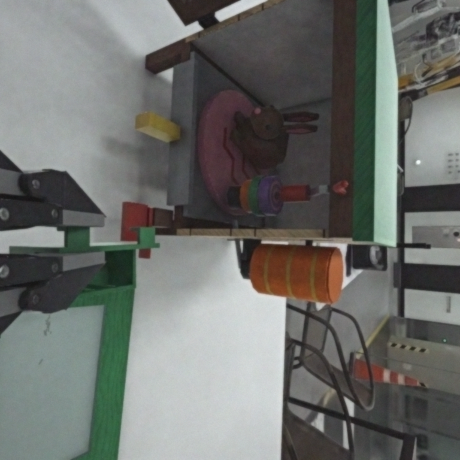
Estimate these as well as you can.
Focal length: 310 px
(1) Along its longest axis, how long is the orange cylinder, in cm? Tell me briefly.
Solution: About 8 centimetres.
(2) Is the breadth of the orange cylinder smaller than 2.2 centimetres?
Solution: No
